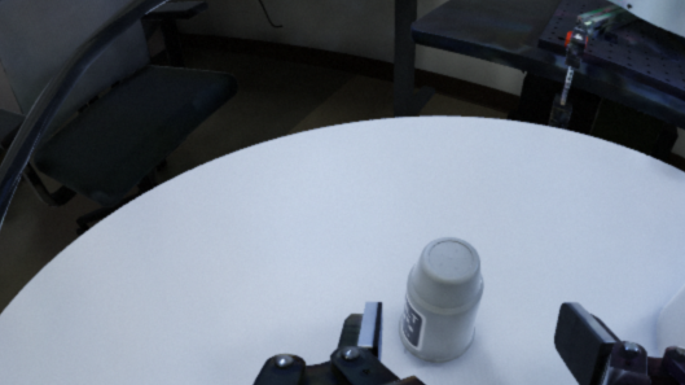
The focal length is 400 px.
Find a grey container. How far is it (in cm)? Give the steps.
Position in the image: (422, 322)
Endpoints: (405, 292), (478, 306)
Span in the image = sqrt((478 - 405)^2 + (306 - 292)^2) = 74 px
Real span ≈ 3.7 cm
Depth = focal length * real span / span in the image = 400 * 3.7 / 74 = 20.0 cm
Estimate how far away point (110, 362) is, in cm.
21.7
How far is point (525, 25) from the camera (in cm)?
47.7
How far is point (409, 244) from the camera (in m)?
0.28
